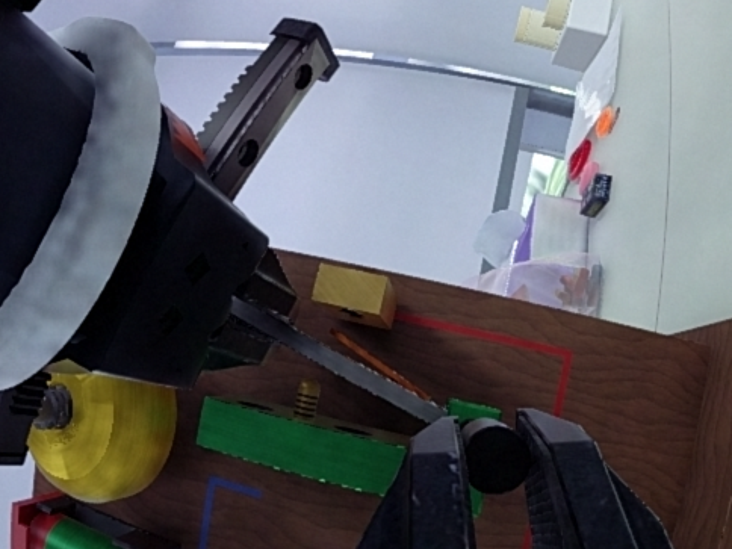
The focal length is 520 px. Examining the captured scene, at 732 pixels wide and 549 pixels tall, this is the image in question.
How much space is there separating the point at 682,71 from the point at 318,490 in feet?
1.159

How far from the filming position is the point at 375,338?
7.69 inches

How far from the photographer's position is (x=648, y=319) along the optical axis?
0.295m

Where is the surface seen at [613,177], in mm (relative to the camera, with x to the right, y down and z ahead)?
(233, -99, 460)

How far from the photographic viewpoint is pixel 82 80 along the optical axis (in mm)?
71

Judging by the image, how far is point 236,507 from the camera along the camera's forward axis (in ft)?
0.617

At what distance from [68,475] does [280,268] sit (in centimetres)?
10.6

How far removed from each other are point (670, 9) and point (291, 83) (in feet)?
1.329

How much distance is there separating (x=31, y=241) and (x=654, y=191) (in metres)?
0.372

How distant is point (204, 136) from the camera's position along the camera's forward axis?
10.3 cm

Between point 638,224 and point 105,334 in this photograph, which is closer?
point 105,334

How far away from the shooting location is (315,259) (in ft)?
0.673

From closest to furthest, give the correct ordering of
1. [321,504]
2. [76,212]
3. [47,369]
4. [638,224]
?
[76,212]
[47,369]
[321,504]
[638,224]

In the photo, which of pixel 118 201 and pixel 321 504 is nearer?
pixel 118 201

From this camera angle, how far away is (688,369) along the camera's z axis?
176 millimetres

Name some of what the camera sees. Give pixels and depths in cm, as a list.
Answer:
- battery (86,546): 16.8 cm
- white box (598,3): 60.3 cm
- armature (357,372): 16.0 cm

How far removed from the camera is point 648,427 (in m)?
0.174

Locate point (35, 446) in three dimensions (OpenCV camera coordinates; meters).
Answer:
(-0.123, 0.057, 0.159)
